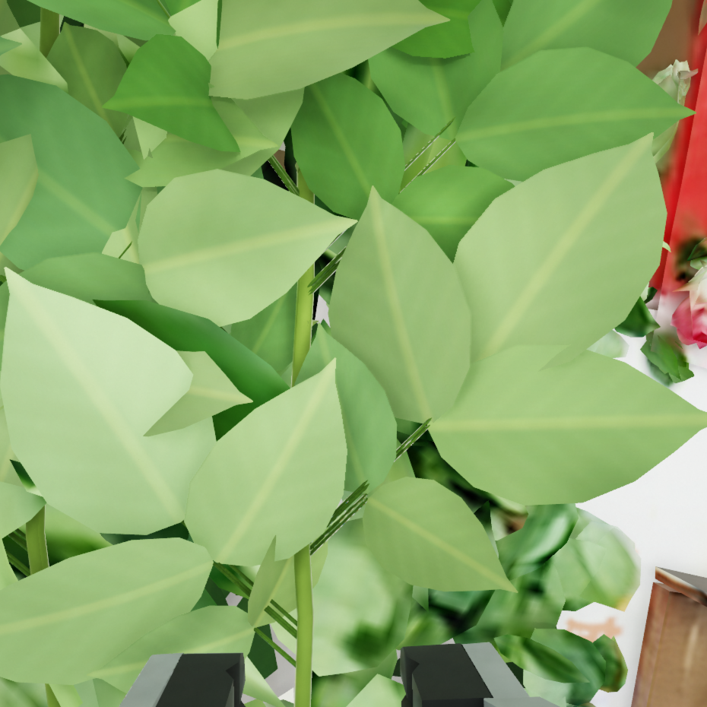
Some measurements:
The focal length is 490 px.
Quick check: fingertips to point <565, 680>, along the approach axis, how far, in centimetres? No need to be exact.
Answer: 16cm
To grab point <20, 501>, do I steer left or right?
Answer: left
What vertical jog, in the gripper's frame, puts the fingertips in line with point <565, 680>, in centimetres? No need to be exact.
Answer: 9cm down
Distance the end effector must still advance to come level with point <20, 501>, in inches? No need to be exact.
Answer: 1in
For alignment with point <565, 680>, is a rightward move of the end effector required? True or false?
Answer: true
